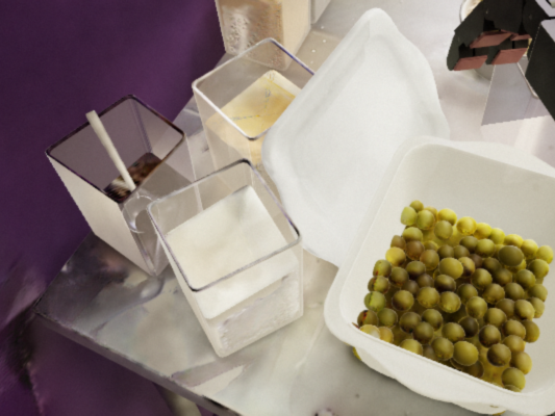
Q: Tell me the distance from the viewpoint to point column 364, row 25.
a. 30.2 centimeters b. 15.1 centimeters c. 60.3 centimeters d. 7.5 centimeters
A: c
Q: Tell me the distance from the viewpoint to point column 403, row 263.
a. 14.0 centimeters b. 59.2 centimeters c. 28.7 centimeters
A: b
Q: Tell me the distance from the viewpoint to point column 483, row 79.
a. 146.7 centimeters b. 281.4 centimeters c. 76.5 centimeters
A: c
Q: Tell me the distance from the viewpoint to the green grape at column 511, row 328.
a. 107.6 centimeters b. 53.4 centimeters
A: b
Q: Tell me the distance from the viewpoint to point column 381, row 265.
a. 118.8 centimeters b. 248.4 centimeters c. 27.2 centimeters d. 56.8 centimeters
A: d
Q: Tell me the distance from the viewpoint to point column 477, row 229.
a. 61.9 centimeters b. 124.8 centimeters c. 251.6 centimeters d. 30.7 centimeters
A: a
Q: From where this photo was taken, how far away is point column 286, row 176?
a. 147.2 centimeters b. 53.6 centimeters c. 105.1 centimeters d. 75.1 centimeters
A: b
